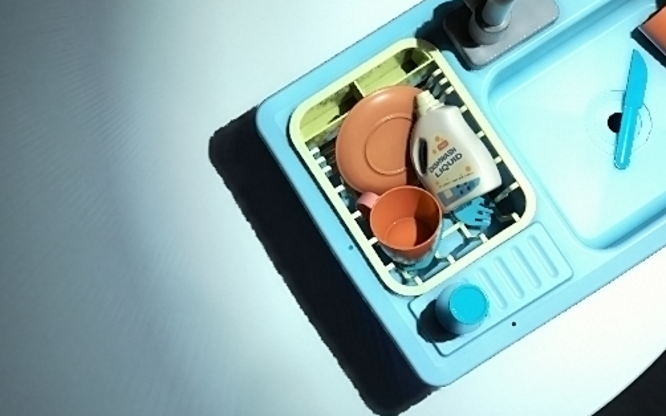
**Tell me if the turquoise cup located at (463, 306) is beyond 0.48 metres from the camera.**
Yes

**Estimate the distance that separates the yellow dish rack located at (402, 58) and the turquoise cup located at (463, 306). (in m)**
Approximately 0.23 metres

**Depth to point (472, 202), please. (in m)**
Approximately 1.22 metres

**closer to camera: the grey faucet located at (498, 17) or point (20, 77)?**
The grey faucet located at (498, 17)

